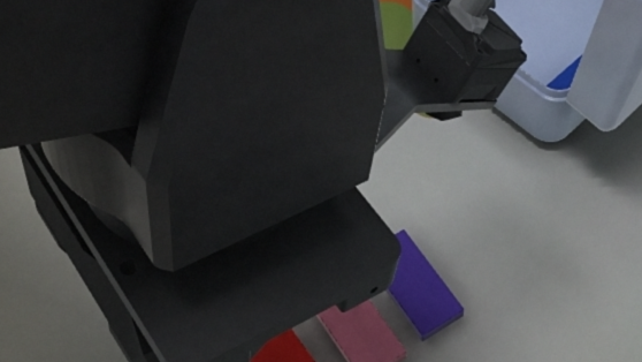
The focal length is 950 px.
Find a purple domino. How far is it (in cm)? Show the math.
Position in the image: (419, 285)
Endpoints: (393, 300), (434, 271)
Span in the image = sqrt((434 - 393)^2 + (300 - 271)^2) = 50 px
True span: about 2.1 cm
Distance from the camera = focal length * true span / span in the image = 950 * 2.1 / 50 = 39.9 cm
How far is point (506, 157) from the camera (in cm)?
42.6
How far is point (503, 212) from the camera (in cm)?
41.1
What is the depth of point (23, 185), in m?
0.41
